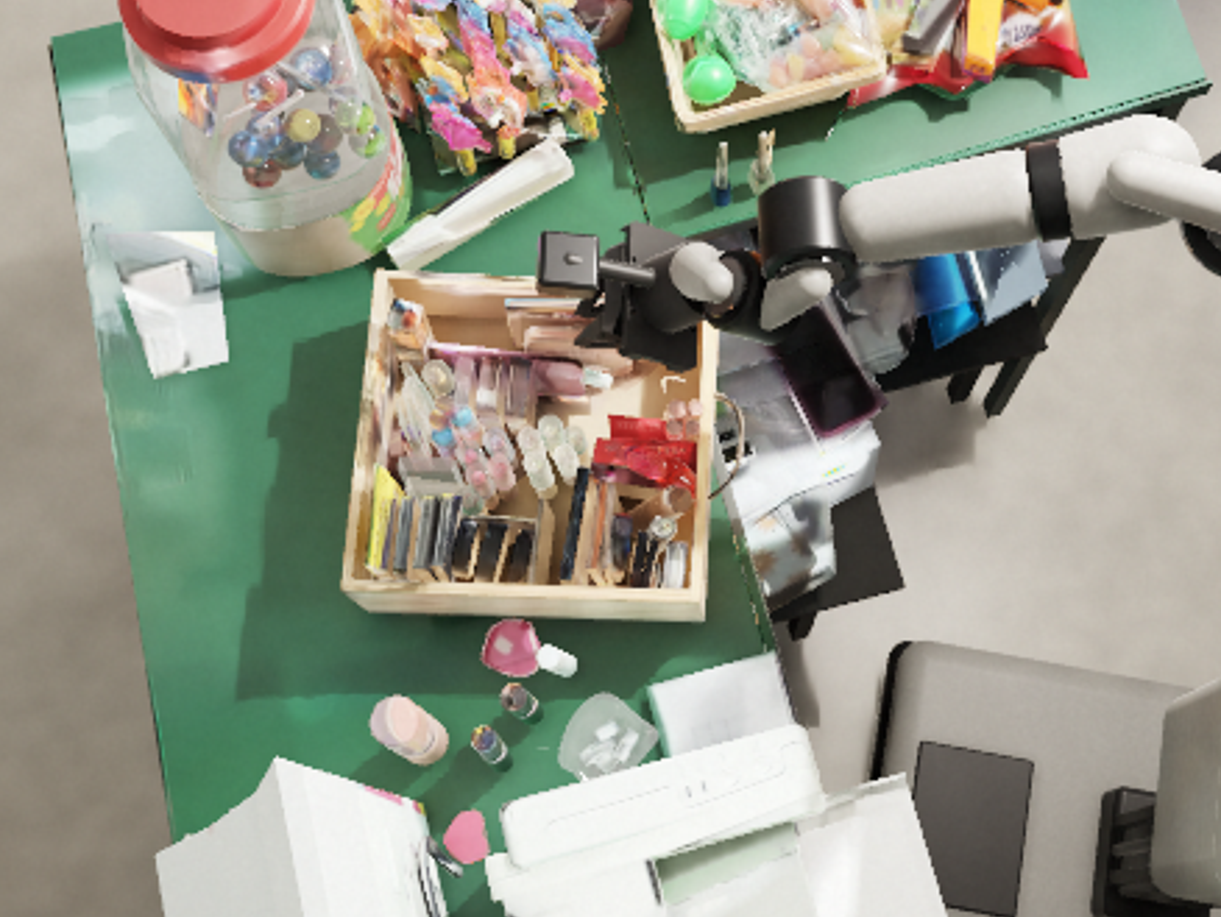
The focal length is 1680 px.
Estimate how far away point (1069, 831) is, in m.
2.15
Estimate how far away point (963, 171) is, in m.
1.08
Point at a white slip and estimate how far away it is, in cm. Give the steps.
Position in the image: (193, 319)
Edges: (131, 306), (220, 295)
Size in the image = sqrt((220 - 131)^2 + (306 - 295)^2) = 90 px
Real size ≈ 7.5 cm
Depth = focal length * real size / size in the image = 1680 * 7.5 / 90 = 140.0 cm
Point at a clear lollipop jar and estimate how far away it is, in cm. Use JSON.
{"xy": [319, 87], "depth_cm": 117.8}
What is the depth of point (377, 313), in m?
1.32
